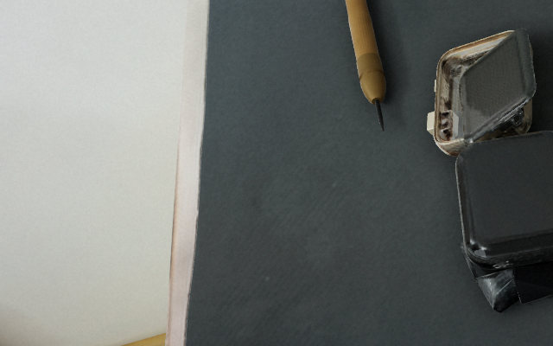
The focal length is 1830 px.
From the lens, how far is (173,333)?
643 millimetres

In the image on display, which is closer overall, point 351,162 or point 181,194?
point 351,162

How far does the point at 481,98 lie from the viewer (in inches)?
23.14

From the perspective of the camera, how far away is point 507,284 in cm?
54.9

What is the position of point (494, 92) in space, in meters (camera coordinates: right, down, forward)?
(0.069, -0.026, 0.584)

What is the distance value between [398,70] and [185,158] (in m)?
0.096

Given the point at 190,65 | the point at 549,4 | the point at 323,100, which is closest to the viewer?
the point at 549,4

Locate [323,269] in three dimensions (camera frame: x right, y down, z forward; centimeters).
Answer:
(1.6, 3.2, 61.1)

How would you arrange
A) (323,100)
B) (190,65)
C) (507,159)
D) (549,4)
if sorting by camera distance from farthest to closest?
1. (190,65)
2. (323,100)
3. (549,4)
4. (507,159)

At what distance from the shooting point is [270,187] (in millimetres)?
646

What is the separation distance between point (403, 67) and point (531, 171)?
0.304 feet

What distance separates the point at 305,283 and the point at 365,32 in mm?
95

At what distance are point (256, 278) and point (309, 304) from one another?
2.8cm

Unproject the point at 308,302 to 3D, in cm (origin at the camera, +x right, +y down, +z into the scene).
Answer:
(1.1, 4.3, 60.7)

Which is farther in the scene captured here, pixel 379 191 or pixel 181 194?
pixel 181 194

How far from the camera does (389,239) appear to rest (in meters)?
0.600

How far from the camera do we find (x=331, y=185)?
629 millimetres

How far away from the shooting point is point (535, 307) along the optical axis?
1.808ft

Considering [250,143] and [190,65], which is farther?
[190,65]

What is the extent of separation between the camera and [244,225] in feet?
2.114

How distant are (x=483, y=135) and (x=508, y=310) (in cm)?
5.8

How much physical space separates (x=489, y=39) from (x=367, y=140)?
0.186 feet

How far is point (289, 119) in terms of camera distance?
25.90 inches
